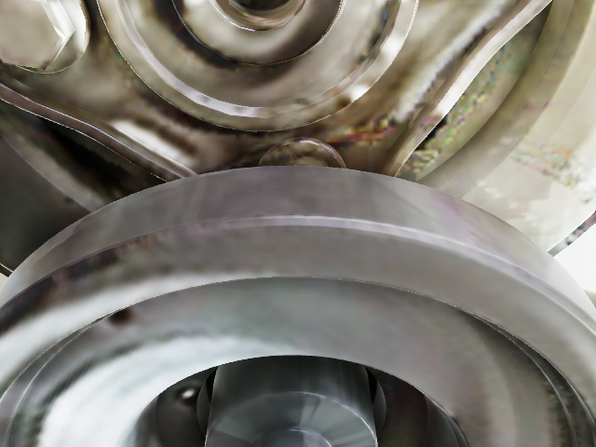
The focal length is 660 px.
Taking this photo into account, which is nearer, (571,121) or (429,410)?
(571,121)

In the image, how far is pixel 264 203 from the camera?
73 millimetres

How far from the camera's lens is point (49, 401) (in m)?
0.092

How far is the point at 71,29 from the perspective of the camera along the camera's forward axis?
80 millimetres

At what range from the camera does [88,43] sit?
83 mm

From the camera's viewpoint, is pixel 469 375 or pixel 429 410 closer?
pixel 469 375

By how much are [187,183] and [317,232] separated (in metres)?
0.019

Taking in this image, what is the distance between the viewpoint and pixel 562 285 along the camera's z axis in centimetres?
7.9

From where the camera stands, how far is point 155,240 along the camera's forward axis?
0.071m

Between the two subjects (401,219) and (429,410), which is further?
(429,410)

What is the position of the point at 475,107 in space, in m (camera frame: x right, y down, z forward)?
(0.026, -0.017, 0.098)

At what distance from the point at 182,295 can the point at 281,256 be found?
18mm

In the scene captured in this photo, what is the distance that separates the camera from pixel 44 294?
0.244 ft

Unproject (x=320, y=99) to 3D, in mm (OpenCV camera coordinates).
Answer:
(3, -16, 86)

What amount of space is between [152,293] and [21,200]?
0.108 ft

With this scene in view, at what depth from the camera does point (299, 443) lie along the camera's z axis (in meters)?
0.102

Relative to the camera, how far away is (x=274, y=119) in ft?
0.283

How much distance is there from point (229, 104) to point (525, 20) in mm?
38

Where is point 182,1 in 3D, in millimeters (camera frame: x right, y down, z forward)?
(-14, -27, 79)

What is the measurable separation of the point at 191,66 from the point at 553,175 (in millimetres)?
53

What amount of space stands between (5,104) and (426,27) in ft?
0.191
